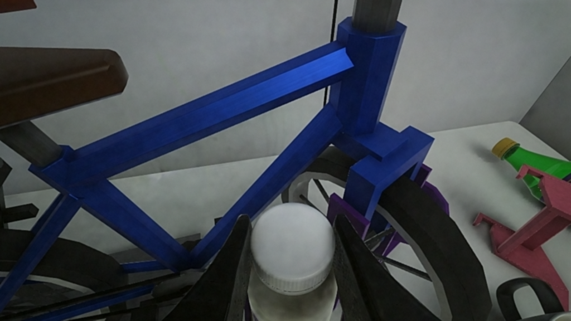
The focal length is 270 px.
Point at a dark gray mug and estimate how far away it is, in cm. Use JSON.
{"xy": [553, 304], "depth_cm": 21.1}
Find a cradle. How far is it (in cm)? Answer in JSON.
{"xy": [533, 259], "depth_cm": 30.4}
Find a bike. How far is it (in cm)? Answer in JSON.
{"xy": [64, 78], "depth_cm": 9.0}
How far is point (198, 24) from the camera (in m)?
0.281
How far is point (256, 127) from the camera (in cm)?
39.2
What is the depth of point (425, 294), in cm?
28.4
